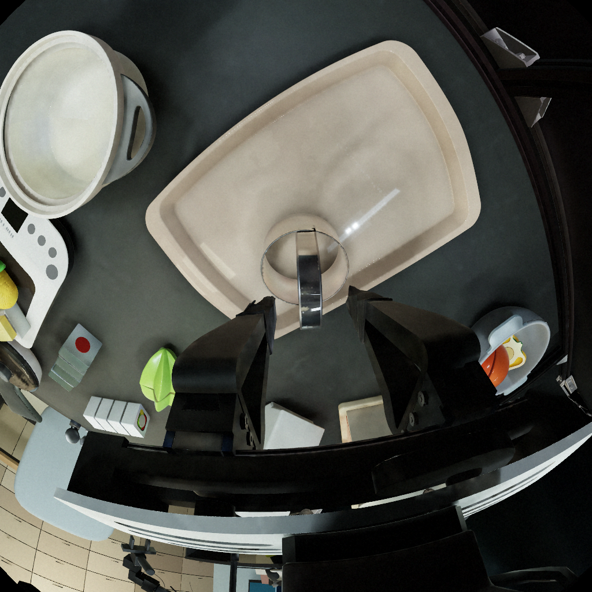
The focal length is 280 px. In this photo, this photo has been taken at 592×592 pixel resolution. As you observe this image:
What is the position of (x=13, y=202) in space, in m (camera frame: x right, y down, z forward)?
(-0.228, -0.075, 0.129)

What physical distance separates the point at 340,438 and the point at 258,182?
1.222ft

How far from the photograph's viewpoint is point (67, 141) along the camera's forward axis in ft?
0.437

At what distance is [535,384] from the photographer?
1.220 ft

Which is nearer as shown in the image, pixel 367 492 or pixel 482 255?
pixel 367 492

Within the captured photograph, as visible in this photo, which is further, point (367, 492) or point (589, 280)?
point (589, 280)

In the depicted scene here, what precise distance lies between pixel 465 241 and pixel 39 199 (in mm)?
326

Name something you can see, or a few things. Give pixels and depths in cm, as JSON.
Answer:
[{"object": "white sushi slice", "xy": [113, 417], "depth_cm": 28.8}, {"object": "silver biscuit cutter", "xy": [309, 259], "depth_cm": 13.7}, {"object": "white round pot", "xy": [76, 146], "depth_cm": 13.7}]

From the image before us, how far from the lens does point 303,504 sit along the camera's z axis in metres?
0.065

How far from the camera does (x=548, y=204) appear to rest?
0.162m

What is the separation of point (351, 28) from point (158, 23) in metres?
0.124

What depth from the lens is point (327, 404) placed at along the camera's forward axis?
32.0 centimetres

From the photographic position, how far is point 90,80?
0.365 feet

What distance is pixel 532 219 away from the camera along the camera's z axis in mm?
189

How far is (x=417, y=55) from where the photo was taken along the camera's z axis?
0.368 feet

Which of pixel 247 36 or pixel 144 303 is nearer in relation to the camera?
pixel 247 36

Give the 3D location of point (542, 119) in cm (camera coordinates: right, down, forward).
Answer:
(19.4, -13.9, 12.3)

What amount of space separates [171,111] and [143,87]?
2.7 cm
